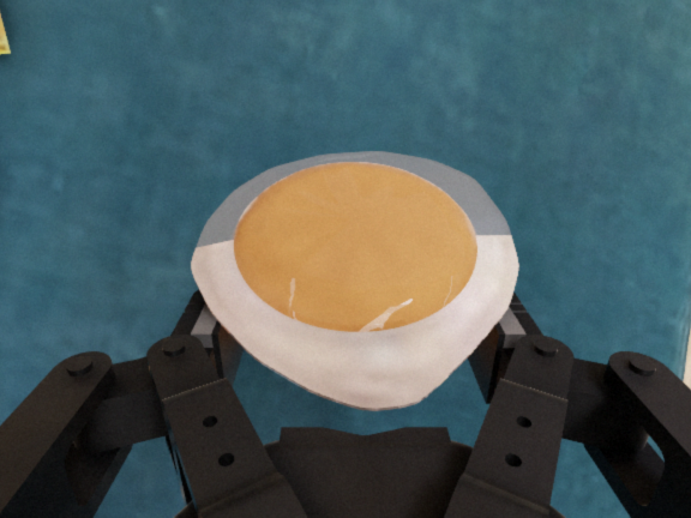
What's the depth to the spot at (x=344, y=18)?
a: 5.6 inches
b: 10.2 inches
c: 1.7 inches
d: 3.0 inches
Answer: b
Pick the nearer of the spot at (x=350, y=427) and the spot at (x=372, y=452).
a: the spot at (x=372, y=452)
b: the spot at (x=350, y=427)
Answer: a
how far is it the spot at (x=372, y=452) to the spot at (x=637, y=314)
a: 3.1 inches
b: 10.2 inches
c: 5.6 inches
d: 1.7 inches
Answer: b
Say how far the spot at (x=592, y=282) is from the spot at (x=350, y=427).
a: 6.4 inches
b: 3.1 inches
Answer: a
Tell me the distance from the viewpoint to the spot at (x=635, y=341).
a: 7.0 inches
b: 10.9 inches
Answer: b
